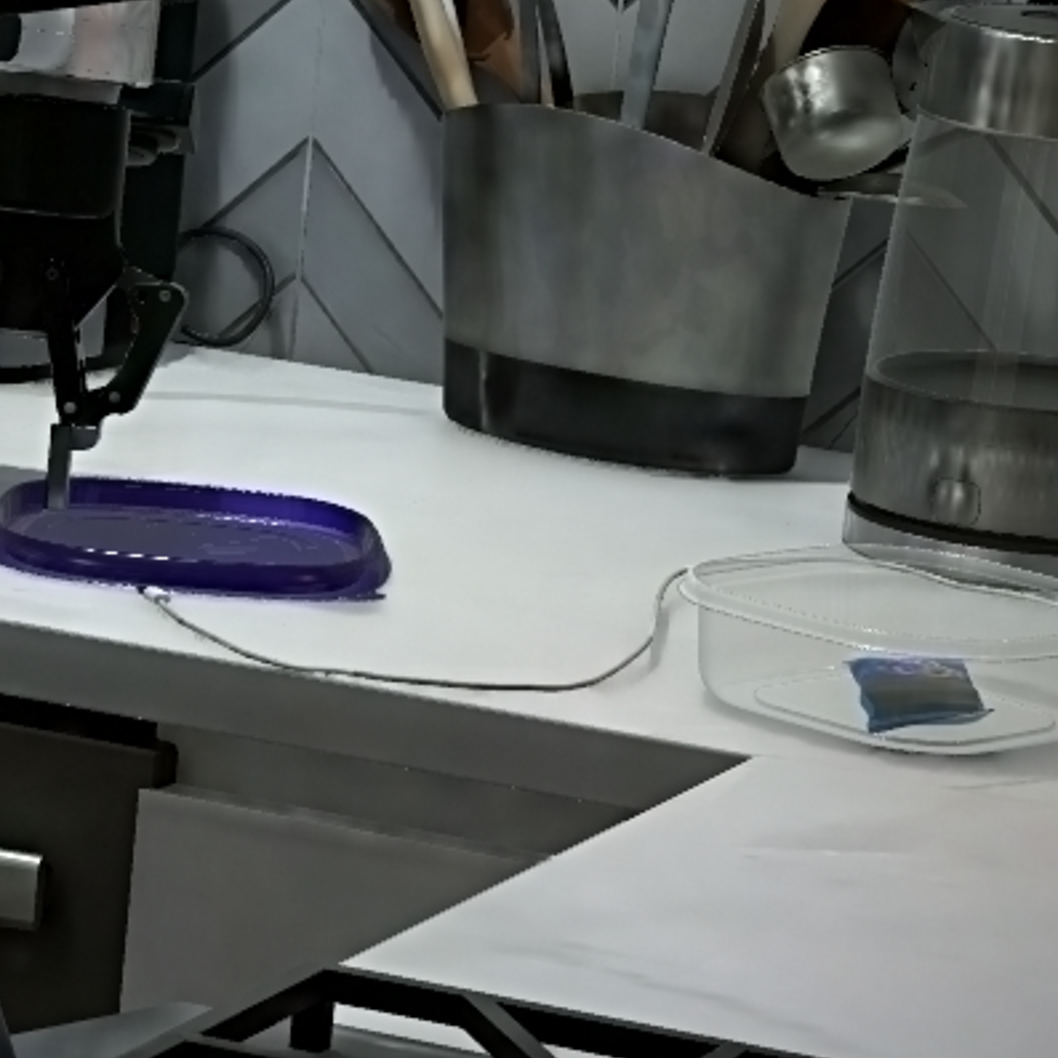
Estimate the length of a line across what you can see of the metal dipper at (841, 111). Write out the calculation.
Real size ~ 5.8 cm
Edges: (768, 115), (897, 109)
Size in pixels = sqrt((897 - 768)**2 + (115 - 109)**2) = 129 px
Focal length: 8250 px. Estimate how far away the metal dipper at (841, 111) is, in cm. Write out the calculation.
Distance = focal length * real size / size in pixels = 8250 * 5.8 / 129 = 370.9 cm
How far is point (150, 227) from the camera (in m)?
3.883
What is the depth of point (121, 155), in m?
3.468
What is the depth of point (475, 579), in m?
3.476
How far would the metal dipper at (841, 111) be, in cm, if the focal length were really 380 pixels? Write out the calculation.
Distance = focal length * real size / size in pixels = 380 * 5.8 / 129 = 17.1 cm
